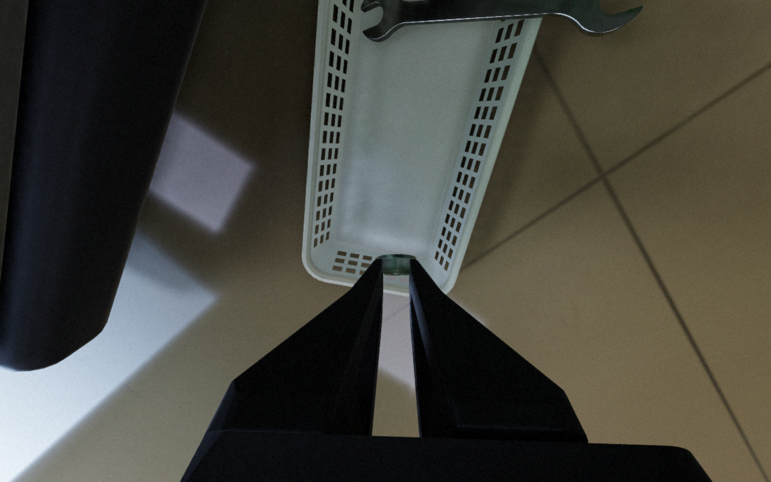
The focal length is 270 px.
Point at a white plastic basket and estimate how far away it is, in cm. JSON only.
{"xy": [392, 159], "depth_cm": 23.7}
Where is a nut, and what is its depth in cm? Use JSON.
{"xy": [394, 264], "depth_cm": 11.0}
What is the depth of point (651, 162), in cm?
23.2
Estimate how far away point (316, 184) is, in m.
0.206
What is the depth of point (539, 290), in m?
0.284
